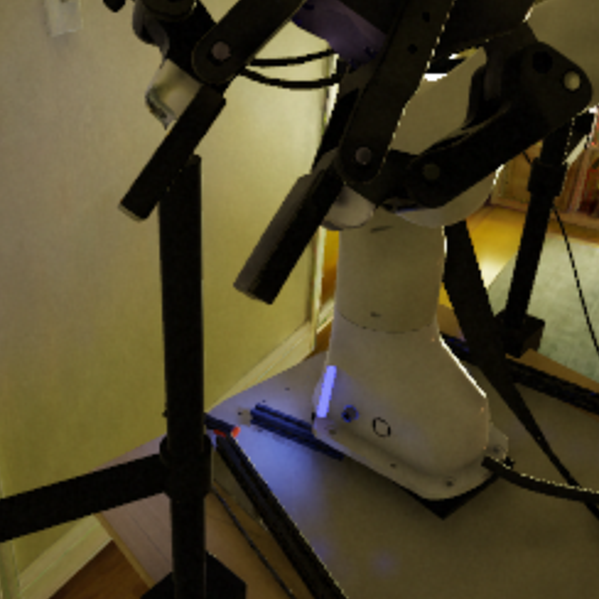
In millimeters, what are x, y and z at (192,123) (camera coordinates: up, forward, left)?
(44, 175, 27)

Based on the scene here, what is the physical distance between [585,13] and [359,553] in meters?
0.538

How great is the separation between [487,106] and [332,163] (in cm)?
5.5

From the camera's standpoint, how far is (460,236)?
78.2cm

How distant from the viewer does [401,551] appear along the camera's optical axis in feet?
2.421

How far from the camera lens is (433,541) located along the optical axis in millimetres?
752

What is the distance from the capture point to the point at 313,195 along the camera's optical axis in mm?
185

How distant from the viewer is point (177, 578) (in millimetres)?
617

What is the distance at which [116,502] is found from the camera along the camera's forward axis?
1.754ft

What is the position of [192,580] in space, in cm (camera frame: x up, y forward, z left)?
(-23.8, 61.6, 9.3)

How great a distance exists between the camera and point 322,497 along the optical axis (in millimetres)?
789

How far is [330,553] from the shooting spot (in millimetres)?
727

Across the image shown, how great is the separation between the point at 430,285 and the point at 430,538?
253mm

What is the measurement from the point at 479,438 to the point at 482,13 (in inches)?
25.86

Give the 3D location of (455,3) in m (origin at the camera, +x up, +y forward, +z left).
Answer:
(0.079, 0.193, -0.040)

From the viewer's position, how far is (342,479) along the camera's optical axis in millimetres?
812
